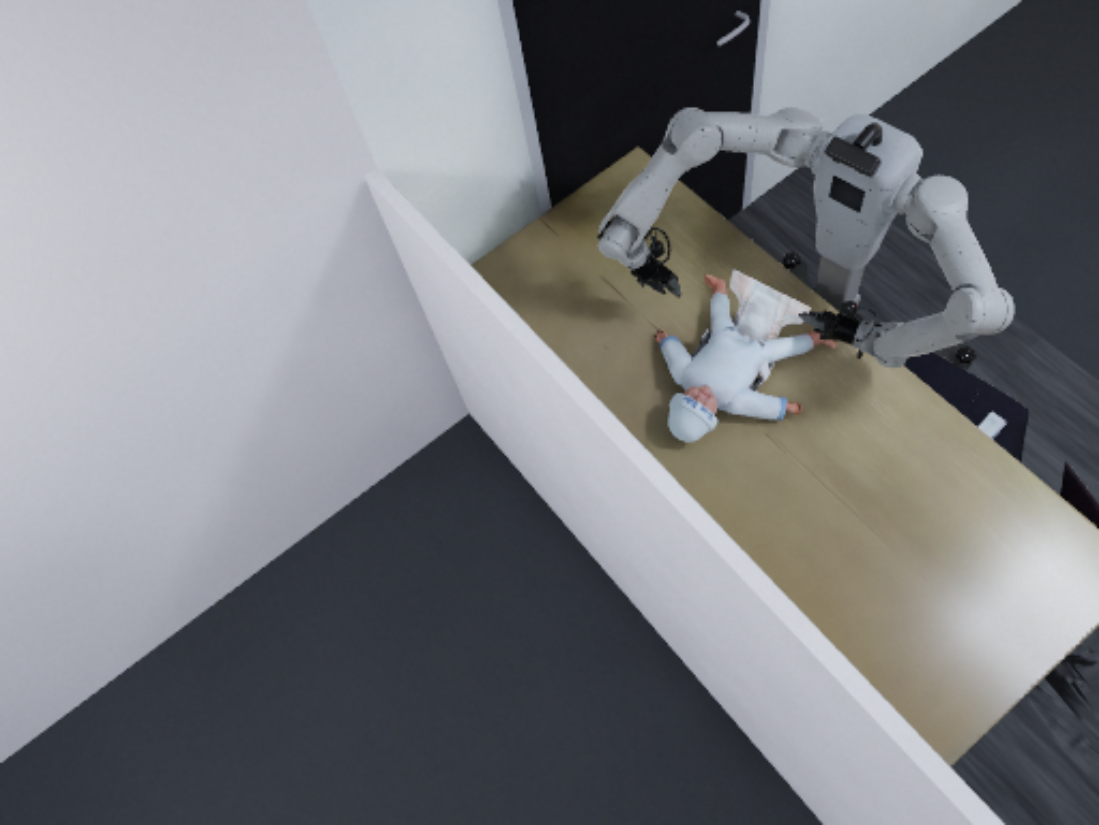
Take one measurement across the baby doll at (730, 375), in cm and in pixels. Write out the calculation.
Real size ≈ 45.5 cm
Edges: (654, 335), (800, 412)
Size in the image = sqrt((800 - 654)^2 + (412 - 335)^2) = 165 px
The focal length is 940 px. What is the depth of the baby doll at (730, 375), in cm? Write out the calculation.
Depth = focal length * real size / size in the image = 940 * 45.5 / 165 = 259.2 cm
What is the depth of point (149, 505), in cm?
270.6
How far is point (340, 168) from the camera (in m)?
2.281
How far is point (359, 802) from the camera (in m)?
2.945
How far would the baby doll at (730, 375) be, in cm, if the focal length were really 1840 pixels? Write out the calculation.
Depth = focal length * real size / size in the image = 1840 * 45.5 / 165 = 507.4 cm
